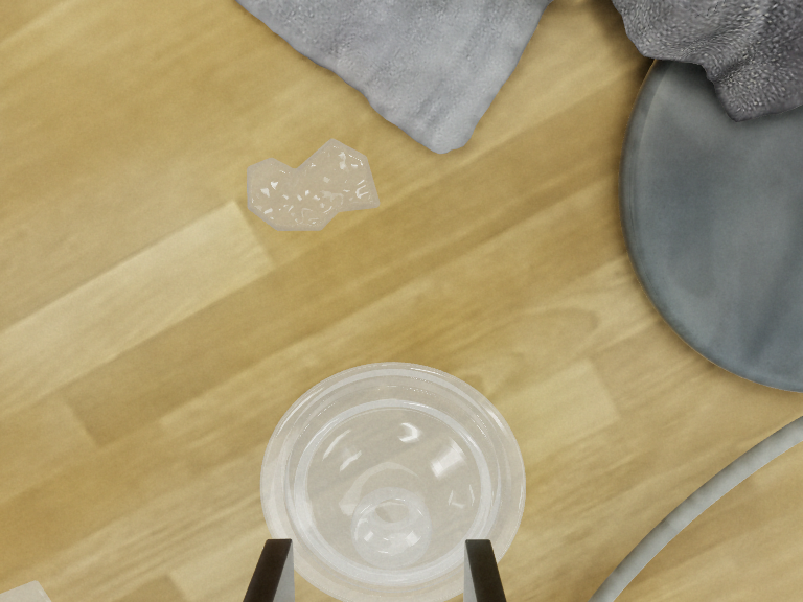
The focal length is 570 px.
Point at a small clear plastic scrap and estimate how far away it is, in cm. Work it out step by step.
Pixel: (278, 187)
Opposite edges: (247, 208), (370, 170)
Size in the image = √((370 − 247)² + (208 − 170)²) = 129 px
Physical size ≈ 4.4 cm
Depth = focal length × physical size / size in the image = 570 × 4.4 / 129 = 19.4 cm
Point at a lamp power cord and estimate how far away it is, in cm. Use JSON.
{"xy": [700, 499], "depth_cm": 18.6}
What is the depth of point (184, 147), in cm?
19.2
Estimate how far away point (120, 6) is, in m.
0.184
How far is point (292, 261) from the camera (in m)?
0.198
